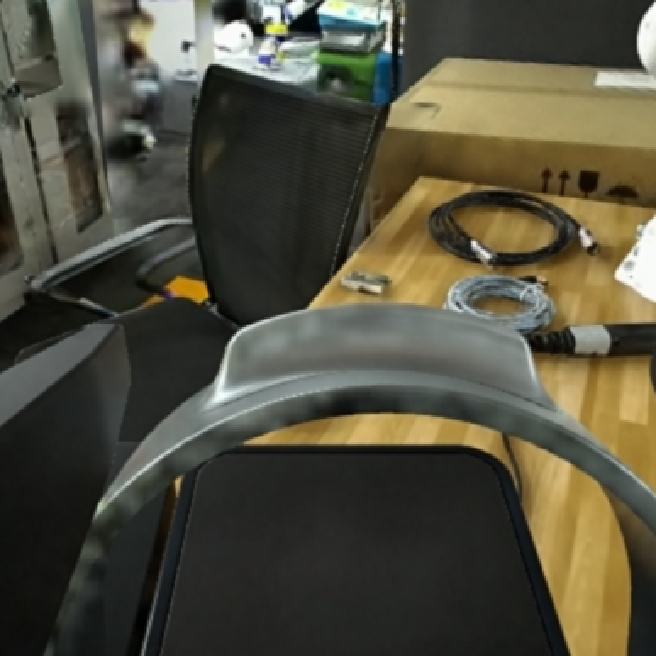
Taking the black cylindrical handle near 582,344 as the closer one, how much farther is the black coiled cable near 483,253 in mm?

205

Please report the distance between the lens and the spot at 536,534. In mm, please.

646

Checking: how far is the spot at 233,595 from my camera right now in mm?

221

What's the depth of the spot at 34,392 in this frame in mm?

82

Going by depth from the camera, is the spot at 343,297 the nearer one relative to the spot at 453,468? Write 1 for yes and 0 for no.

0

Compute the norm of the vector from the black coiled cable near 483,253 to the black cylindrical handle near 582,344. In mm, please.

252

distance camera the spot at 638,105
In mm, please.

1457

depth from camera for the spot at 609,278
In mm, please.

1050

